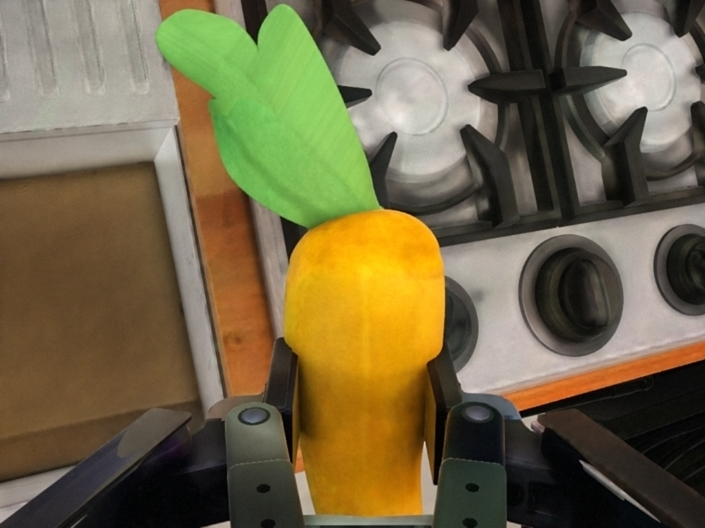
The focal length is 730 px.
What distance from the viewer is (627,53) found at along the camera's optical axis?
15.07 inches

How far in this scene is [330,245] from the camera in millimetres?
178

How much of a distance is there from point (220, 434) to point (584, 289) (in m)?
0.233

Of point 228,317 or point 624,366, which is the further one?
point 624,366

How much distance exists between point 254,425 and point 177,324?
249mm

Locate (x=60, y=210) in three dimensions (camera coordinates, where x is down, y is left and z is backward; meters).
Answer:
(-0.029, 0.155, -0.387)

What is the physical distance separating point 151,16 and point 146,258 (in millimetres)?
131

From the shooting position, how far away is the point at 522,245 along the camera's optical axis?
1.163ft

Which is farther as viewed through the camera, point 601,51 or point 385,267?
point 601,51

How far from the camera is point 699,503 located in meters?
0.124

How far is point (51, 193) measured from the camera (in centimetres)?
38.7

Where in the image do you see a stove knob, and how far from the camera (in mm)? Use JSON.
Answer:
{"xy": [574, 296], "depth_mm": 342}

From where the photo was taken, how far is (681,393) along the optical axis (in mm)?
974

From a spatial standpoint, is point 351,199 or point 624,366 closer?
point 351,199

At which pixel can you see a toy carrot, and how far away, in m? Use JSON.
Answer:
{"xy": [273, 139], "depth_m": 0.183}

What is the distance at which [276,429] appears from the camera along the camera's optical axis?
14.9 centimetres

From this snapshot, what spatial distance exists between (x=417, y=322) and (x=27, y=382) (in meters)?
0.259

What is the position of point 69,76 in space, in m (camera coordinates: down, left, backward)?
(-0.078, 0.118, -0.303)

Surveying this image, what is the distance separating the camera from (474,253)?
0.345 meters
